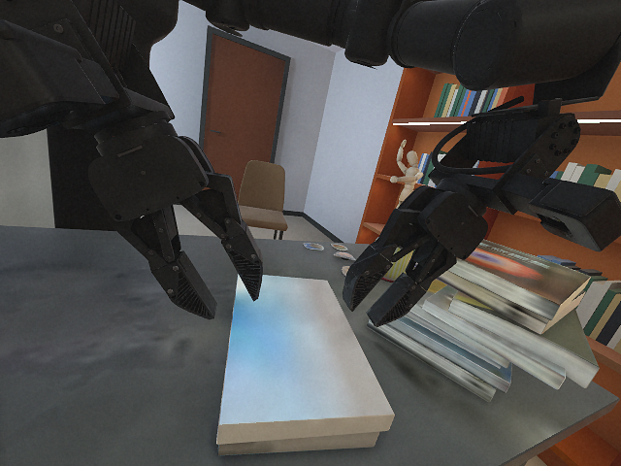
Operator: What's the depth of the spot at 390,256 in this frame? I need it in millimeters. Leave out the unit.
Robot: 275
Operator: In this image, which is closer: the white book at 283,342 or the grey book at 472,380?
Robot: white book
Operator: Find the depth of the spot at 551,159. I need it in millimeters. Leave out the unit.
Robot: 235
